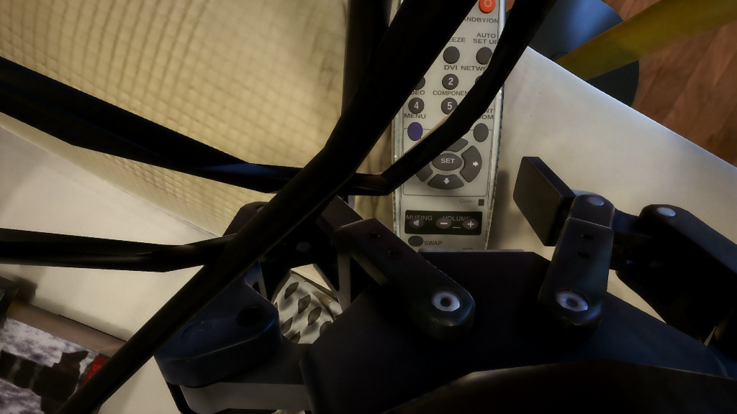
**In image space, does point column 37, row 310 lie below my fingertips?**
yes

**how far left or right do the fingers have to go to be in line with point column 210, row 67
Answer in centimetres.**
left by 10.7

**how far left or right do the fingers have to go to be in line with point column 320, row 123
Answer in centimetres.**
left by 5.4

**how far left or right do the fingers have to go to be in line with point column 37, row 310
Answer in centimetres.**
left by 37.5

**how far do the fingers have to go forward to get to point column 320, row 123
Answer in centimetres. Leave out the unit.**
1.6

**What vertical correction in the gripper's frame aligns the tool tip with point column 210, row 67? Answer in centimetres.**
up by 4.0

